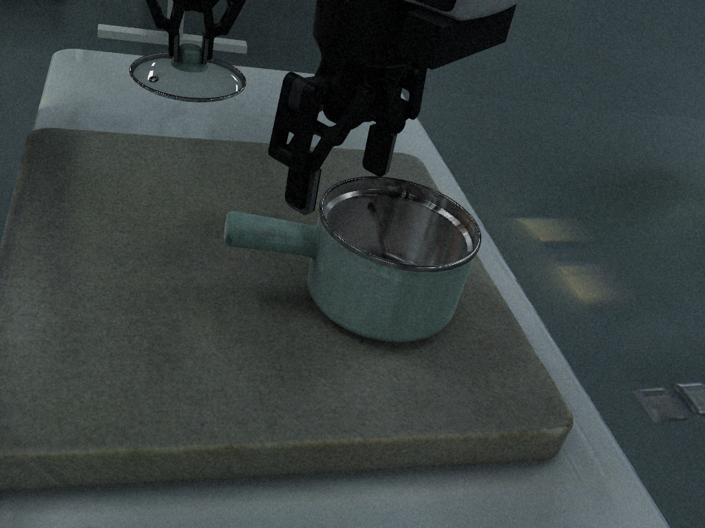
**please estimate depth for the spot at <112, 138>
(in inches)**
37.4

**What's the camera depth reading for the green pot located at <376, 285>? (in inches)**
26.9

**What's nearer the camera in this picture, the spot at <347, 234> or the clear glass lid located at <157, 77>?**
spot at <347, 234>

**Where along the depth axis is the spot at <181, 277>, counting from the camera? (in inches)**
29.7

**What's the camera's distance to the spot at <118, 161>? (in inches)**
35.8

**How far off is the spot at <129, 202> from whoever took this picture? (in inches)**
33.2

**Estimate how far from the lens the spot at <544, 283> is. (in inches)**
95.0

